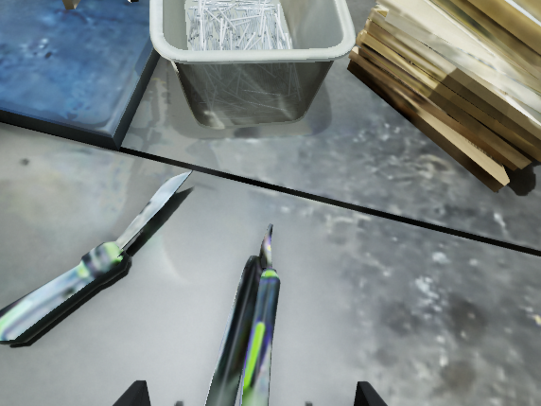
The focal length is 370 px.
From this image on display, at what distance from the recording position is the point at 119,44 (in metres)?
0.282

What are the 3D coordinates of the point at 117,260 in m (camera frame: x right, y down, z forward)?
(-0.087, 0.033, 0.208)

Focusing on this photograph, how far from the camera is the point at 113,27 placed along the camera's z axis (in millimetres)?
288

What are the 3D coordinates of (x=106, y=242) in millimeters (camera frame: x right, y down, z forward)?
(-95, 23, 211)

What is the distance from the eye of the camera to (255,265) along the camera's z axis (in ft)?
0.708

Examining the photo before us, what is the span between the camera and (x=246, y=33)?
319 millimetres

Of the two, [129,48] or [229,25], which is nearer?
[129,48]

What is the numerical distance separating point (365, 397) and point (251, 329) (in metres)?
0.110

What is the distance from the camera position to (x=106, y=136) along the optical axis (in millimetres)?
246

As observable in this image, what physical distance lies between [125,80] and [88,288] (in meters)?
0.150

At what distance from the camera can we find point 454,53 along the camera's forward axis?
24.8 cm

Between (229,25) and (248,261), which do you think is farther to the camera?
(229,25)

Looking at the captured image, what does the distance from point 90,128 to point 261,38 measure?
16.3 cm

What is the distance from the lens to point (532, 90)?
0.235 metres

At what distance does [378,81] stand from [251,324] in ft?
0.709

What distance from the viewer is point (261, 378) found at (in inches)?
7.48

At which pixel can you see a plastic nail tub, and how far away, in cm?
(241,78), 23.2 cm

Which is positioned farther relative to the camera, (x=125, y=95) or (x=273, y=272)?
(x=125, y=95)
